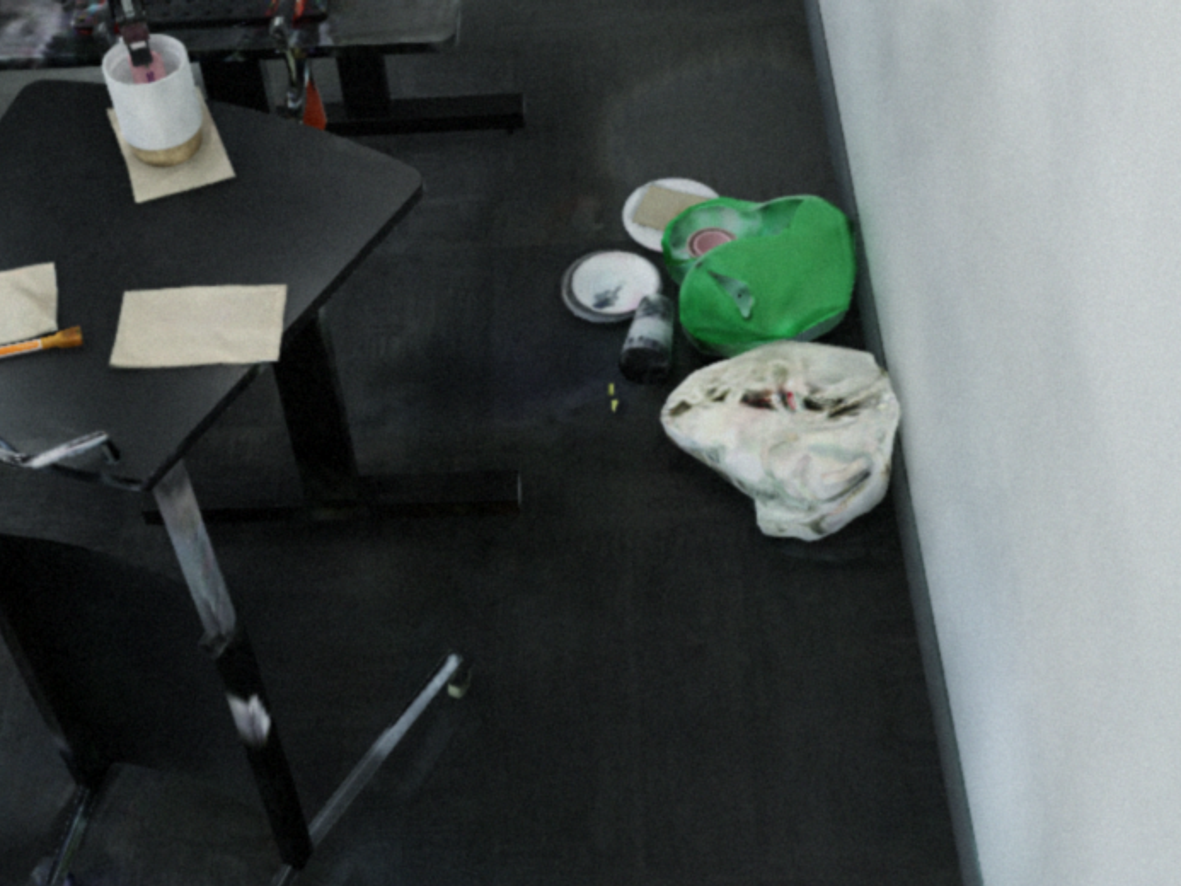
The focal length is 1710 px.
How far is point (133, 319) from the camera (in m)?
1.696
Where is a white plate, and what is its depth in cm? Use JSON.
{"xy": [617, 292], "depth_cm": 305.5}
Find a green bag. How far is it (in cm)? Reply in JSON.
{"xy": [786, 275], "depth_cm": 284.3}
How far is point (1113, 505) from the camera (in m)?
1.550
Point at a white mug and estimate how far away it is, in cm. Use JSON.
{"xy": [157, 113], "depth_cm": 177.1}
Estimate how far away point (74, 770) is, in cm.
233.7
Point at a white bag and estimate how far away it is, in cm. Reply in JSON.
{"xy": [832, 406], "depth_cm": 265.2}
